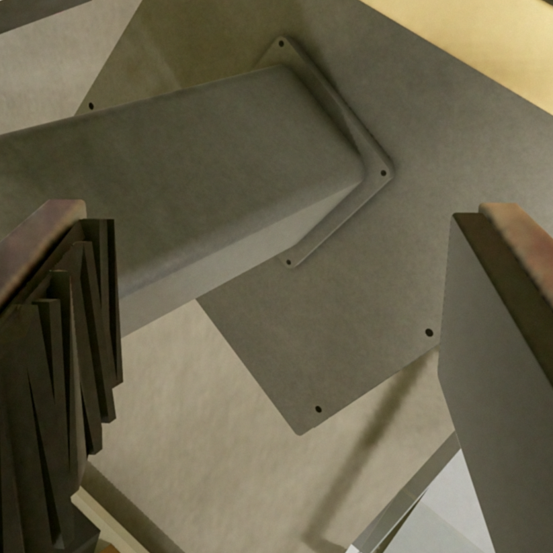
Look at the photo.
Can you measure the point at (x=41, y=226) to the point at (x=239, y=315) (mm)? Straight line: 956 millimeters.
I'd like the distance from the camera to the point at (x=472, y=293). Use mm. 73 millimeters.
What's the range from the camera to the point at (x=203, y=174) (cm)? It's 68.7 centimeters away.
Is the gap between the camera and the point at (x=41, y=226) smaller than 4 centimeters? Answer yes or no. No
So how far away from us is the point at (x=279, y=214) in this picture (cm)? Looks like 72.6 centimeters.
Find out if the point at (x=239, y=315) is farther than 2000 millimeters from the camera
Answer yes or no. No
